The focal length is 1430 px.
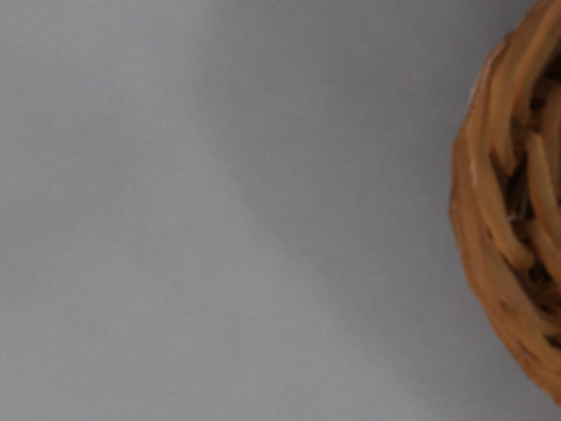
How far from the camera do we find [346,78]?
26.2cm

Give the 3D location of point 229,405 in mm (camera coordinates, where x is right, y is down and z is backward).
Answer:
(-10, 37, -268)

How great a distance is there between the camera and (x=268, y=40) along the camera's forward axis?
25.8 centimetres

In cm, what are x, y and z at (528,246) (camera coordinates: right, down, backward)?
(3.5, 0.5, -20.8)

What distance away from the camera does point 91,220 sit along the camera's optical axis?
257mm

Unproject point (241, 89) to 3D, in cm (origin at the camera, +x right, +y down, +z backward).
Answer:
(-0.7, -2.2, -25.9)

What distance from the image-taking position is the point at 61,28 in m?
0.25

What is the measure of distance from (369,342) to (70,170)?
0.07 meters

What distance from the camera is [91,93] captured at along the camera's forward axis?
253 mm

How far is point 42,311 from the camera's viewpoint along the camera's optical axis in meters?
0.26

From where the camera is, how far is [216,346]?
26.5 centimetres

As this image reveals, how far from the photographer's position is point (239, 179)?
0.26 meters

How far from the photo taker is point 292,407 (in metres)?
0.27
